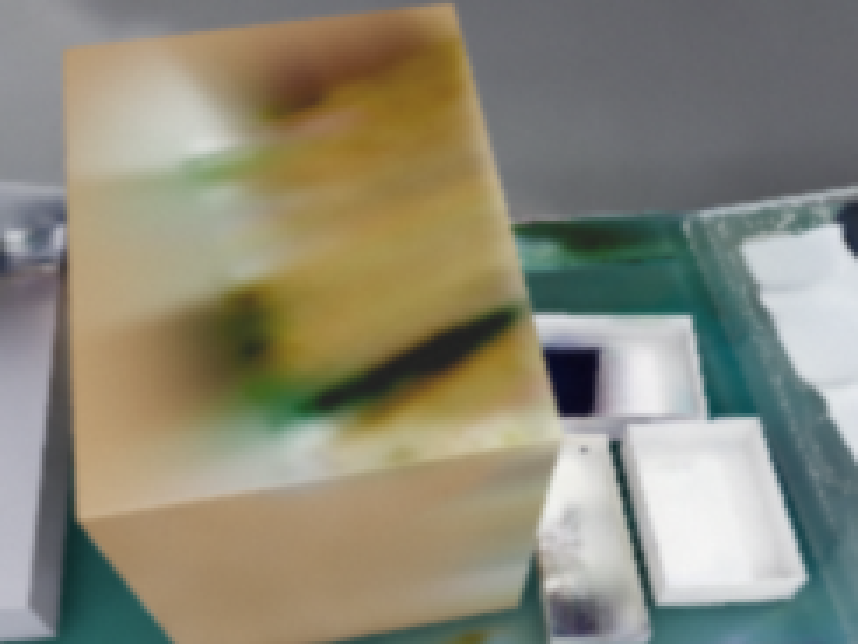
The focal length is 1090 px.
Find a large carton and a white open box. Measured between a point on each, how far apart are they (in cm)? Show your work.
Large carton: at (288, 271), depth ≈ 57.6 cm
White open box: at (730, 488), depth ≈ 85.5 cm
Gap across the image ≈ 31.5 cm
Depth gap = 85.5 - 57.6 = 27.9 cm
Total distance = √(gap across the image² + depth gap²) = √(31.5² + 27.9²) = 42.1 cm
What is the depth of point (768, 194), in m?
2.028
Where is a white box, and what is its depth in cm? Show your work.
Location: (642, 358)
Edge pixels: (612, 315), (630, 423)
Size in pixels = √((630 - 612)² + (423 - 315)²) = 109 px
True size ≈ 9.0 cm
Depth = focal length · true size / size in pixels = 1090 · 9.0 / 109 = 90.0 cm
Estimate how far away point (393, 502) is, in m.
0.571
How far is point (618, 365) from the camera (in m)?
0.901
